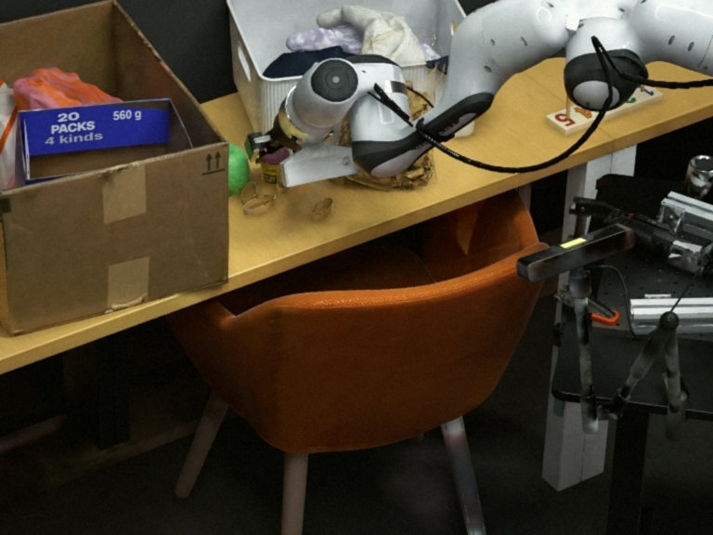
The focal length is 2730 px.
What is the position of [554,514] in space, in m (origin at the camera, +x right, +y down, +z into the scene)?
(0.358, 0.446, 4.933)

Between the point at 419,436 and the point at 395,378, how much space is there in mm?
778

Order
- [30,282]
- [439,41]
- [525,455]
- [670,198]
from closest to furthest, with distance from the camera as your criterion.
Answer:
[30,282] < [670,198] < [439,41] < [525,455]

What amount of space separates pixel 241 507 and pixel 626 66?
4.513 ft

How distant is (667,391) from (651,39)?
0.514 m

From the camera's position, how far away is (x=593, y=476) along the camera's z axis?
5024 millimetres

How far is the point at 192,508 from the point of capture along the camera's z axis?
193.68 inches

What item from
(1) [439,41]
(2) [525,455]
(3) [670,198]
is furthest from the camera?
(2) [525,455]

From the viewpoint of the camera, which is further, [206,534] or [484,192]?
[206,534]

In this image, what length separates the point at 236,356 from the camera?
431.6 cm

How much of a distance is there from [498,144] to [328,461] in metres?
0.795

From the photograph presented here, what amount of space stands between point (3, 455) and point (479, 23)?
4.793 feet

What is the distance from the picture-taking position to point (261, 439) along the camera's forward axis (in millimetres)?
5086

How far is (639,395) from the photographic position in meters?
4.005

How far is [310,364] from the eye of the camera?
4.247m

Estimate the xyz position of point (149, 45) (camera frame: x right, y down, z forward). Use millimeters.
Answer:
(-323, -348, 4272)

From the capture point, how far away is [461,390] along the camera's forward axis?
4462mm

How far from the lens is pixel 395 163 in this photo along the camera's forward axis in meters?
4.140

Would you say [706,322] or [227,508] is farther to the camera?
[227,508]

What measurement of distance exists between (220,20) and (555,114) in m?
0.592

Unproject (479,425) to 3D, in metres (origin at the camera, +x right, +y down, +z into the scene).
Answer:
(0.232, 0.298, 5.138)

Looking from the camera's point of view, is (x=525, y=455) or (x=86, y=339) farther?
(x=525, y=455)

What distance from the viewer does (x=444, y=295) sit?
4.150 metres
